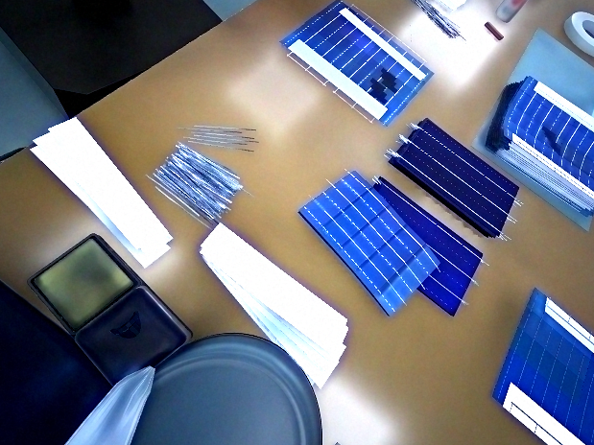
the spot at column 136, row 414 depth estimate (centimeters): 27
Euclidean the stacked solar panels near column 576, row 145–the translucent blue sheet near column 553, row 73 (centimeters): 20
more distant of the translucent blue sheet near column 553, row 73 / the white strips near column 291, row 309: translucent blue sheet
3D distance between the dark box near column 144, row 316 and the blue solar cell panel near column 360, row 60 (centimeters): 50
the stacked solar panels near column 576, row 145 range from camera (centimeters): 59
